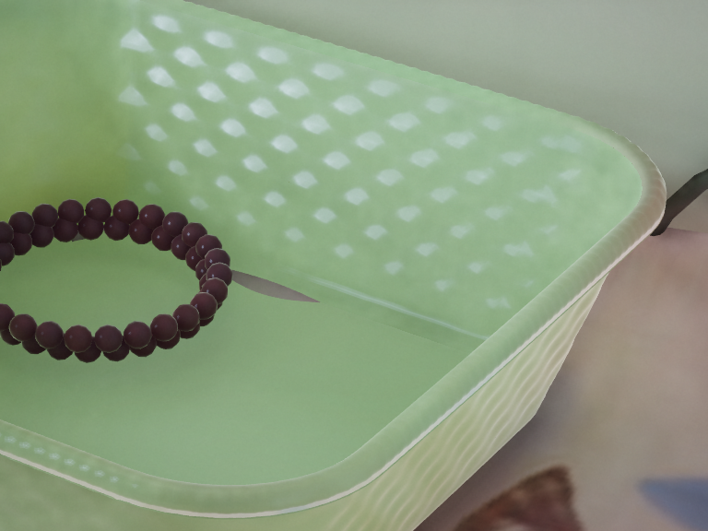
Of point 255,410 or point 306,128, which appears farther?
point 306,128

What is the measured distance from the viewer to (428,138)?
0.624 metres

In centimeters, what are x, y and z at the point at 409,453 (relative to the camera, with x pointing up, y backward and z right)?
(-3.4, -52.0, 1.0)

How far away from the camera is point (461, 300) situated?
2.048 ft

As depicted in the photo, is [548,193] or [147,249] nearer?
[548,193]

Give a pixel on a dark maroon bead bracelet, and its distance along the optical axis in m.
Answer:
(146, 339), 0.601 m

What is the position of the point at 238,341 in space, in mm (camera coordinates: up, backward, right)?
(-17, -621, -25)

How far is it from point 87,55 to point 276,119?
5.1 cm

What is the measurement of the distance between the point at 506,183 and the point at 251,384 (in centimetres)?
7.1

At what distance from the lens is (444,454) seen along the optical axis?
546mm

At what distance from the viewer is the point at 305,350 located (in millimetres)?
619

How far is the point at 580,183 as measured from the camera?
1.990 ft

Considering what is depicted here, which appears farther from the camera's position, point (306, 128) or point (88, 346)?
point (306, 128)

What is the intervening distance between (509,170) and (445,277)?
0.029 m

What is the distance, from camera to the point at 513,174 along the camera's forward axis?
2.017 feet

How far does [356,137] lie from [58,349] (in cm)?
8.4

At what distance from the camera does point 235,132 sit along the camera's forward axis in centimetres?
64.7

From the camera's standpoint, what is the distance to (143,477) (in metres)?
0.477
